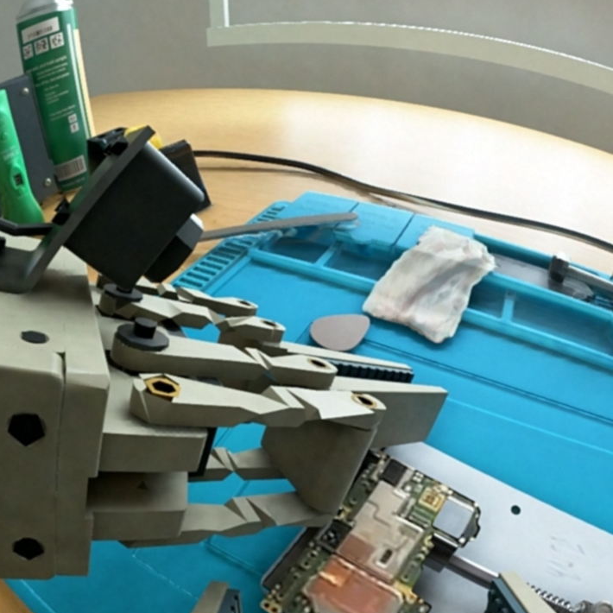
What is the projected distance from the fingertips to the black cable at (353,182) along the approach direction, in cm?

Around 26.4 cm to go.

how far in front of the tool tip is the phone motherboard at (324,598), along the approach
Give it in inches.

Looks like 0.5 in.

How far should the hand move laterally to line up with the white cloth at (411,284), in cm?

Approximately 3.8 cm to the right.

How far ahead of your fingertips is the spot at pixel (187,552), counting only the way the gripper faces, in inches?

1.6 in from the fingertips.

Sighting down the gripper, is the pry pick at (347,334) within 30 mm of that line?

No

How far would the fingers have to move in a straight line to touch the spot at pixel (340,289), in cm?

The gap is 17.6 cm.

